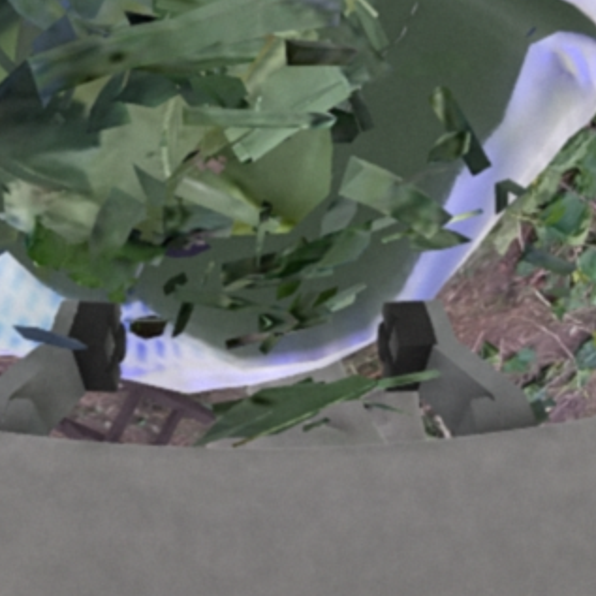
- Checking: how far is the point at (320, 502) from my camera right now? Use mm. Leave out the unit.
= 85
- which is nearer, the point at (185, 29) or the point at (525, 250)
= point at (185, 29)
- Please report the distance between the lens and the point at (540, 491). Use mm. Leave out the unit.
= 87
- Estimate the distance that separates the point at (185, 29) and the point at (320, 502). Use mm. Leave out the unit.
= 99
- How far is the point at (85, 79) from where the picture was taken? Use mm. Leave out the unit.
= 105
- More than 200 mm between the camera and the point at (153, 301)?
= Yep
